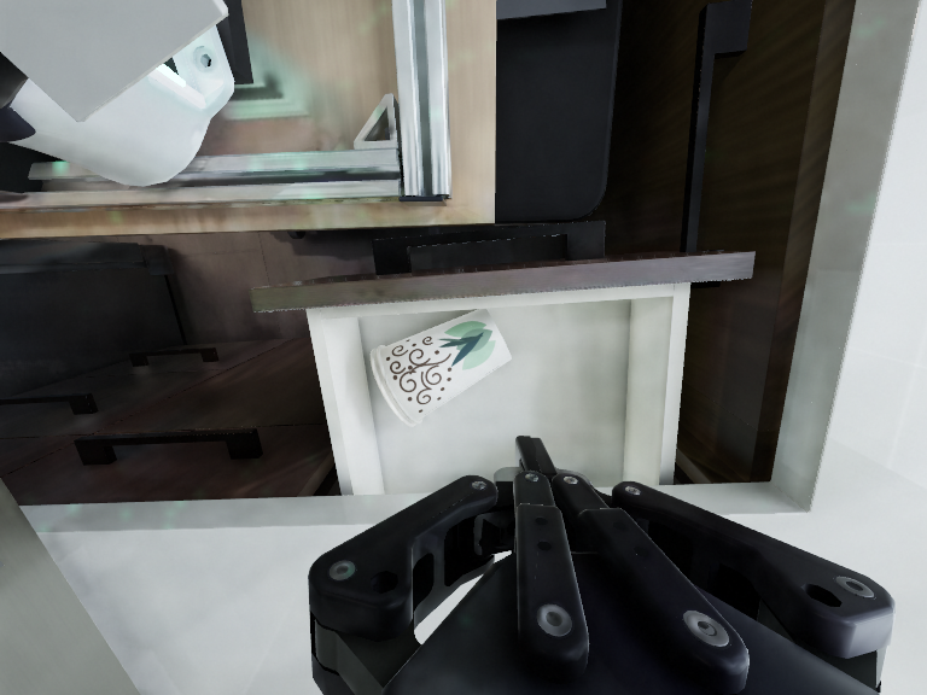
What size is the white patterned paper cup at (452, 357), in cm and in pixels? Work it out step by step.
Actual span ≈ 12.1 cm
Edges: (382, 393), (500, 334)
Span in pixels = sqrt((500 - 382)^2 + (393 - 334)^2) = 132 px
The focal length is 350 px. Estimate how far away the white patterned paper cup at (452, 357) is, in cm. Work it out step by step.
Depth = focal length * actual span / span in pixels = 350 * 12.1 / 132 = 32.1 cm
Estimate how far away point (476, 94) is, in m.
0.309
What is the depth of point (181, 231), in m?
0.355
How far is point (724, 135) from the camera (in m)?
0.308
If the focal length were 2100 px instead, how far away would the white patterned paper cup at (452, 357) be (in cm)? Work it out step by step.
Depth = focal length * actual span / span in pixels = 2100 * 12.1 / 132 = 192.5 cm
